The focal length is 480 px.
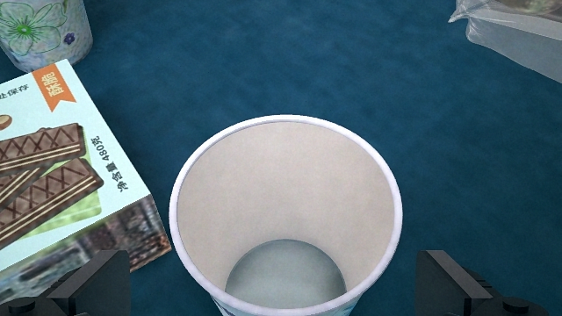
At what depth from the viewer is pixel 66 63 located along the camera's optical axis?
24.1 centimetres

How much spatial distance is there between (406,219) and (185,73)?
0.537ft

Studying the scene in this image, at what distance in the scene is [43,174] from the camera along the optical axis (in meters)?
0.202

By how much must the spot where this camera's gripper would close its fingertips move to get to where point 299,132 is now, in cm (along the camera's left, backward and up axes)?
(-0.9, -2.6, 4.6)

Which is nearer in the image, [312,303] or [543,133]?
[312,303]

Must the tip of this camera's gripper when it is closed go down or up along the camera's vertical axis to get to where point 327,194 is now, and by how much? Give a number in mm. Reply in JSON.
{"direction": "up", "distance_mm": 22}

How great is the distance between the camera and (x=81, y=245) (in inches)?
7.53

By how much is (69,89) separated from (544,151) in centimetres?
25.2

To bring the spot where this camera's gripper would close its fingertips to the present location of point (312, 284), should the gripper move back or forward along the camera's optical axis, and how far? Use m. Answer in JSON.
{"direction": "forward", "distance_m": 0.065}

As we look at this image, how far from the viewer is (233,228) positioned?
0.667ft

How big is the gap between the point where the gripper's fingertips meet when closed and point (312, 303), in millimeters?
68

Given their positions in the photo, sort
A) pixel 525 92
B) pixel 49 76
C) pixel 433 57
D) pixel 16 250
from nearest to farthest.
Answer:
pixel 16 250, pixel 49 76, pixel 525 92, pixel 433 57

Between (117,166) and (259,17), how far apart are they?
181 mm

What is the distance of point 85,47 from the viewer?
314mm

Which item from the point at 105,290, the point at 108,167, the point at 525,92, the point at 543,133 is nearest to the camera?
the point at 105,290

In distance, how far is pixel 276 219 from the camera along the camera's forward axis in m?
0.215

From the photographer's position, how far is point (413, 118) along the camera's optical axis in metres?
0.282

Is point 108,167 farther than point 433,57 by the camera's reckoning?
No

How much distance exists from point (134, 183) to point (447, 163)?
16.4cm

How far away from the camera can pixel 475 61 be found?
312mm

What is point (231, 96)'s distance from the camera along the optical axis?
294 mm

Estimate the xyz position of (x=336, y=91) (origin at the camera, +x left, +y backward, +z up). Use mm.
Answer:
(-34, -296, 41)

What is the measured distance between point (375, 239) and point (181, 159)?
13.2 cm

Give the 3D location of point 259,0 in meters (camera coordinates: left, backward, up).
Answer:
(0.016, -0.354, 0.116)

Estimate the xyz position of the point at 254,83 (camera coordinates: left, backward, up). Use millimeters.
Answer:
(17, -301, 46)

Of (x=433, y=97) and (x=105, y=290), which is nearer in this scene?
(x=105, y=290)

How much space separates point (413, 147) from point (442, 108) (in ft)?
0.121
